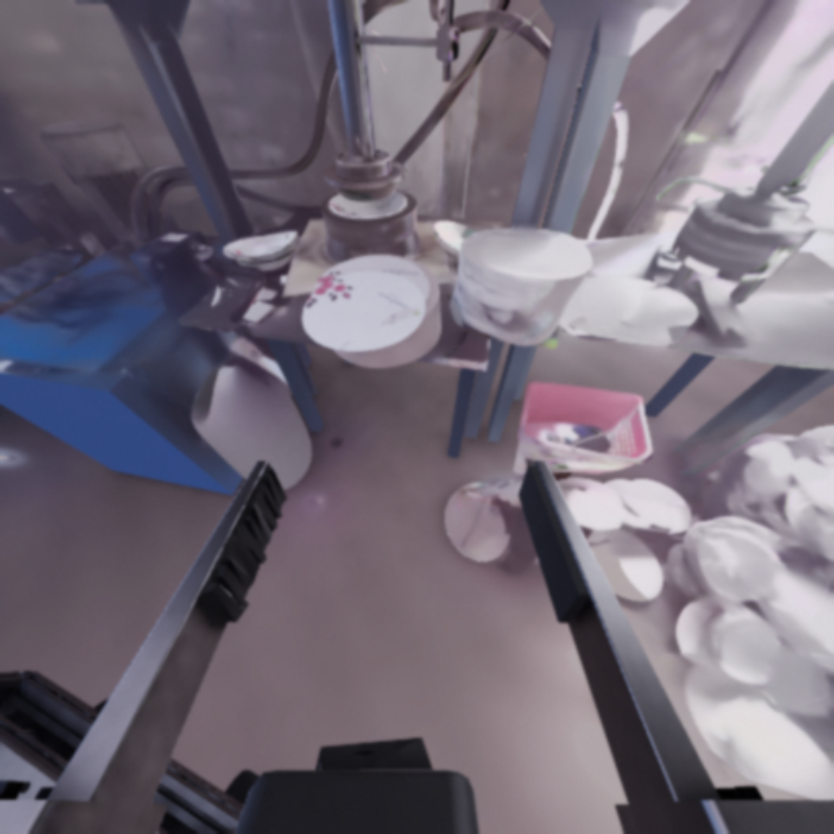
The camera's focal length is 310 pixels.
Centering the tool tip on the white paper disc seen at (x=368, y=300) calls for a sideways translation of 72mm left.
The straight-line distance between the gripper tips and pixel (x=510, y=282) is 449mm.
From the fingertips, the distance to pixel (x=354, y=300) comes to 449mm.
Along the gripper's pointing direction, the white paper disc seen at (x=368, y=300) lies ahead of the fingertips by 432mm.
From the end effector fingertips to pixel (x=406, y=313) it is 405mm.
